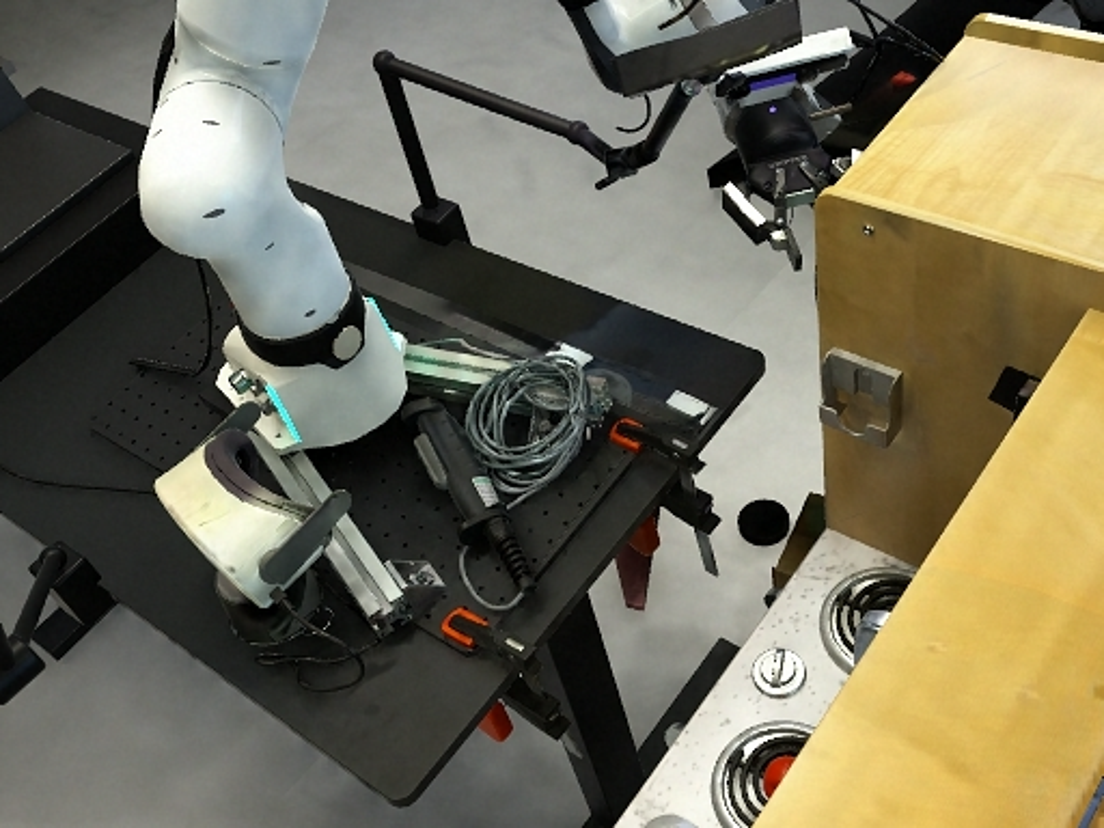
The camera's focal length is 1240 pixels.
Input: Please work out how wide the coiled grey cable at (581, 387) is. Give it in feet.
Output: 0.4 ft
